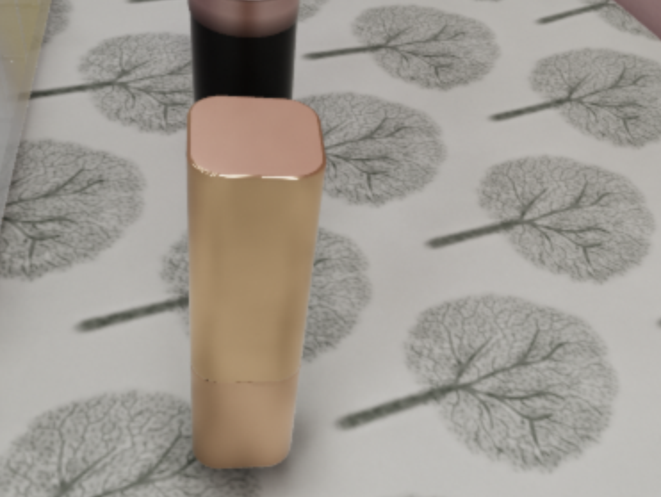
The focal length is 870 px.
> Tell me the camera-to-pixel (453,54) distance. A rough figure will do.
approximately 29 cm
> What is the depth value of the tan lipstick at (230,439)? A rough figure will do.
approximately 17 cm
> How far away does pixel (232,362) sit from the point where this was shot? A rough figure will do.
approximately 15 cm
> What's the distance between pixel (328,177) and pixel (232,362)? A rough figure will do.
approximately 10 cm
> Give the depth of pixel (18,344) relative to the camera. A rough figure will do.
approximately 19 cm
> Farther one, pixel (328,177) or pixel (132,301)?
pixel (328,177)
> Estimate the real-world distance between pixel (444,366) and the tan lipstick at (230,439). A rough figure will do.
approximately 6 cm
